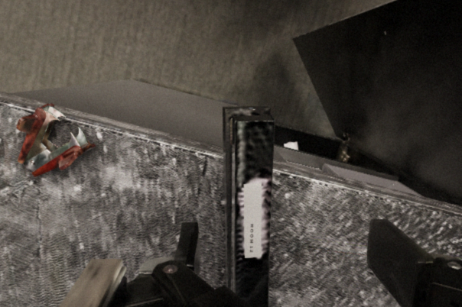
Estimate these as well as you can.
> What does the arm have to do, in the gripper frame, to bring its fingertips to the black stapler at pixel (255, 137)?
left by 0.1 inches, up by 1.2 inches, forward by 3.1 inches
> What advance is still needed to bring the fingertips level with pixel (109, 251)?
5.3 inches
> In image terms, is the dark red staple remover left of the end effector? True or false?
true
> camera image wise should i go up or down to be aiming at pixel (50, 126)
up
